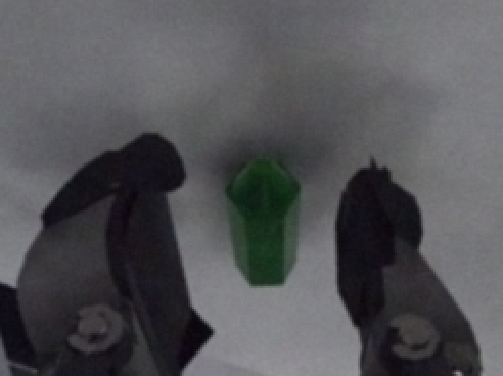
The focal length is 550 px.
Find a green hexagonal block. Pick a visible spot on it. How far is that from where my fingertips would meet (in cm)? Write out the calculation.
Where the fingertips would meet: pixel (260, 195), depth: about 13.1 cm
Green hexagonal block: pixel (260, 236), depth: about 13.2 cm
Ahead = object depth - fingertip depth = 13.2 - 13.1 = 0.1 cm
Right of the fingertips: about 0.0 cm
Down from the fingertips: about 1.0 cm
Straight-line distance = sqrt(ahead^2 + right^2 + down^2) = sqrt(0.1^2 + 0.0^2 + 1.0^2) = 1.0 cm
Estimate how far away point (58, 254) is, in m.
0.084
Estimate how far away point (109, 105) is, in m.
0.113
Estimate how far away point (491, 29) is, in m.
0.098
